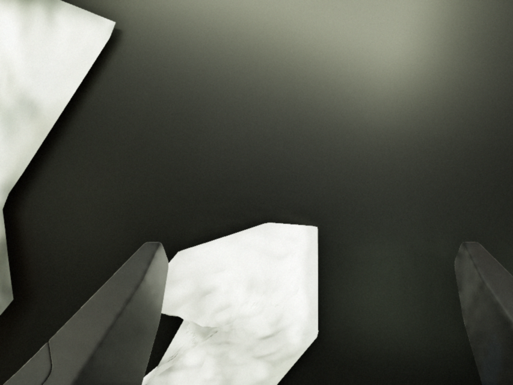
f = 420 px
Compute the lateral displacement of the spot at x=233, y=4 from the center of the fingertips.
About 2.6 centimetres left, I think.
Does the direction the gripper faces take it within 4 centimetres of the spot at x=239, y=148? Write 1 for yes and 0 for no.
1
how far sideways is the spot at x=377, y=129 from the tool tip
2.3 centimetres right to line up with the spot at x=377, y=129.
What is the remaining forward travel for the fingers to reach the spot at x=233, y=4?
About 7.2 centimetres.
